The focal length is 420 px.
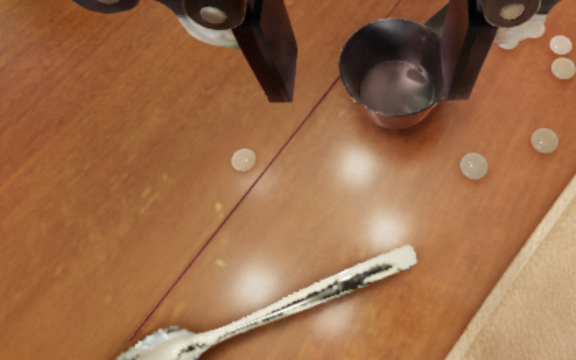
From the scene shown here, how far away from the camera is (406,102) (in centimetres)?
31.7

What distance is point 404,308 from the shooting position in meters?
0.277

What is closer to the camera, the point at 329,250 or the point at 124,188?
the point at 329,250

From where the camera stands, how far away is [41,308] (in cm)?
34.4

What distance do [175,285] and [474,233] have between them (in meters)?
0.207

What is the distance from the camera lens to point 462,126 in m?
0.302

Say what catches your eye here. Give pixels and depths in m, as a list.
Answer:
- dark measuring cup (403, 49): 0.321 m

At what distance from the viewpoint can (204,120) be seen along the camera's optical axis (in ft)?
1.184

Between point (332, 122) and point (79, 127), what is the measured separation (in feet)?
0.669

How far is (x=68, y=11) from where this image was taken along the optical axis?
17.14 inches

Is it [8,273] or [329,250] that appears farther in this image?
[8,273]

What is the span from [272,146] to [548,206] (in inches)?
8.36

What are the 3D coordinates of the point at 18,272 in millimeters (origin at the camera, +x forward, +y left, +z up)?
(357, 171, -54)

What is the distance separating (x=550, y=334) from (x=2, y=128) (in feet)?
1.446

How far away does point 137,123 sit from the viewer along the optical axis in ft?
1.231

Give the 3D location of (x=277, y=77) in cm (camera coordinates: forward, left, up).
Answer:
(11.2, 0.0, 2.9)

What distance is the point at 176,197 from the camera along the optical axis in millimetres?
345
